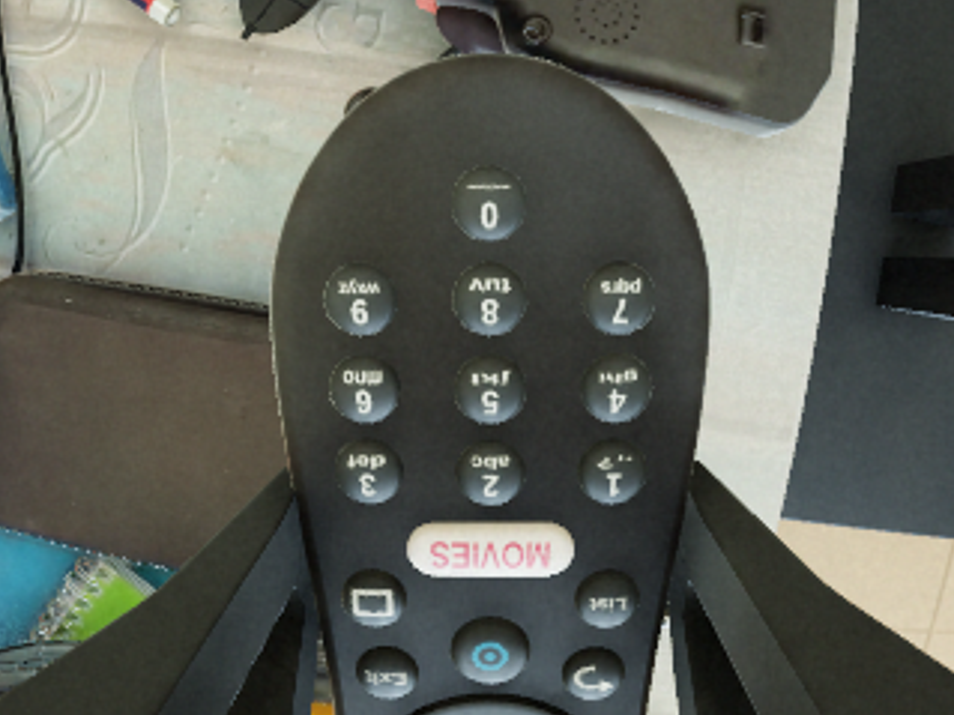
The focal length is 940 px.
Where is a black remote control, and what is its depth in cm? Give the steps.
Pixel: (500, 339)
Edge pixels: (302, 535), (681, 535)
Size in pixels = 681 - 302 = 379 px
True size: about 4.1 cm
Distance from the camera = focal length * true size / size in pixels = 940 * 4.1 / 379 = 10.2 cm
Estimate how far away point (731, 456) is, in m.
0.358
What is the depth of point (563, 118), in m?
0.089
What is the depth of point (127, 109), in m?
0.364
